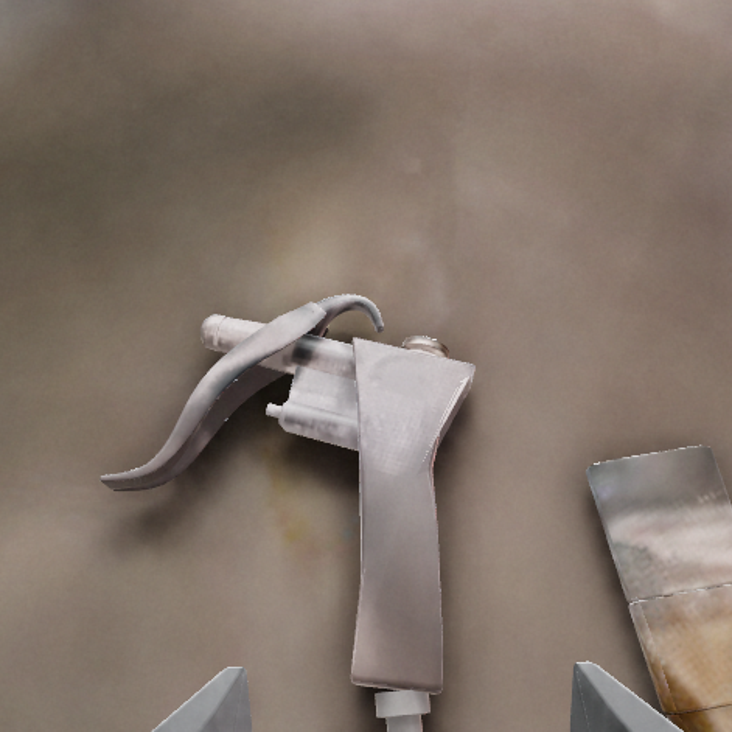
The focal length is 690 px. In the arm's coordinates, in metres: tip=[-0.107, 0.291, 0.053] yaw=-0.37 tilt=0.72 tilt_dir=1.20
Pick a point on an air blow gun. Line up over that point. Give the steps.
Air blow gun: at (393, 397)
Going straight down, the gripper lands at: (406, 692)
Gap right in the image ≈ -0.002 m
Gap up in the image ≈ 0.081 m
Image right, in the arm's axes = (cos(yaw), sin(yaw)) = (cos(-0.37), sin(-0.37)) = (0.932, -0.362)
Image up, in the arm's axes = (-sin(yaw), cos(yaw)) = (0.362, 0.932)
Move = gap right × image right + gap up × image up = -0.002 × (0.932, -0.362) + 0.081 × (0.362, 0.932) = (0.027, 0.076) m
Target = tip + move = (-0.107, 0.291) + (0.027, 0.076) = (-0.080, 0.367) m
Length of the move = √(0.027² + 0.076²) = 0.081 m
Lined up before the move (within 0.02 m)? 0.081 ≥ 0.02, so no
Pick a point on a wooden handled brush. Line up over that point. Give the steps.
Wooden handled brush: at (659, 499)
Going straight down, the gripper lands at: (406, 692)
Gap right in the image ≈ 0.074 m
Gap up in the image ≈ 0.049 m
Image right, in the arm's axes = (cos(yaw), sin(yaw)) = (cos(-0.37), sin(-0.37)) = (0.932, -0.362)
Image up, in the arm's axes = (-sin(yaw), cos(yaw)) = (0.362, 0.932)
Move = gap right × image right + gap up × image up = 0.074 × (0.932, -0.362) + 0.049 × (0.362, 0.932) = (0.087, 0.019) m
Target = tip + move = (-0.107, 0.291) + (0.087, 0.019) = (-0.020, 0.310) m
Length of the move = √(0.087² + 0.019²) = 0.089 m
Lined up before the move (within 0.02 m)? 0.089 ≥ 0.02, so no
